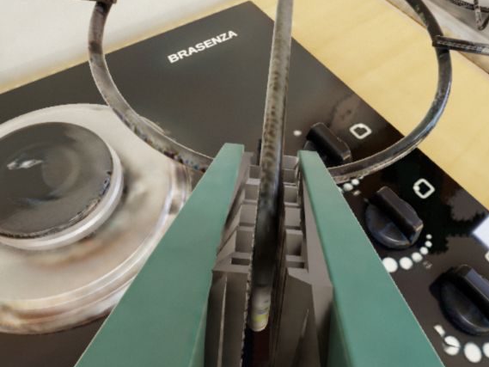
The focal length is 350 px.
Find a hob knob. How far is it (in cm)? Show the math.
Position in the image: (387, 228)
Endpoints: (369, 198), (414, 243)
Apparent size = sqrt((414 - 369)**2 + (243 - 198)**2) = 64 px
True size ~ 3.6 cm
Depth = focal length * true size / apparent size = 350 * 3.6 / 64 = 19.7 cm
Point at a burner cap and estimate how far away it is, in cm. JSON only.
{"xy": [32, 161], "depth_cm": 17.1}
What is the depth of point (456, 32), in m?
0.315
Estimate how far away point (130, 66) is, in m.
0.259
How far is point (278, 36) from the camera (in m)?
0.080
